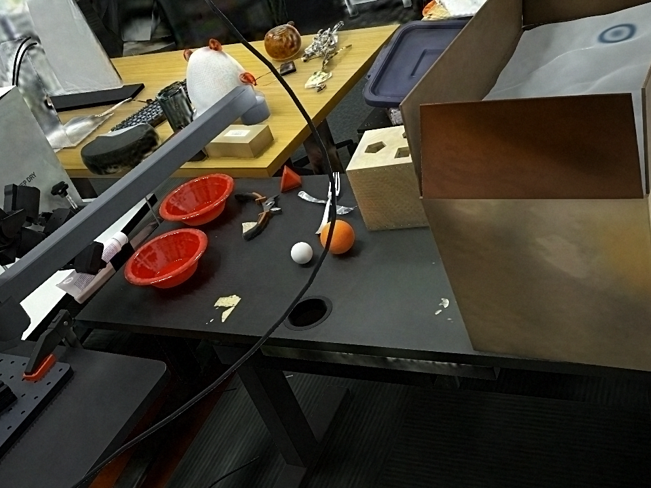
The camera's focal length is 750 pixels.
Q1. Check which of pixel (321, 345) and the red bowl at (192, 202) is farther from the camera.
A1. the red bowl at (192, 202)

Q2. Say the depth of the cylindrical container at (171, 107). Use meters.
A2. ~1.95 metres

Q3. distance camera pixel (57, 218)
Use meters.
A3. ~1.41 metres

Q4. Figure out whether pixel (154, 254) or pixel (308, 442) is nearer the camera.
A4. pixel (154, 254)

Q5. how far behind pixel (491, 282), depth-wise, is pixel (456, 451)? Use meters.
A5. ~0.88 metres

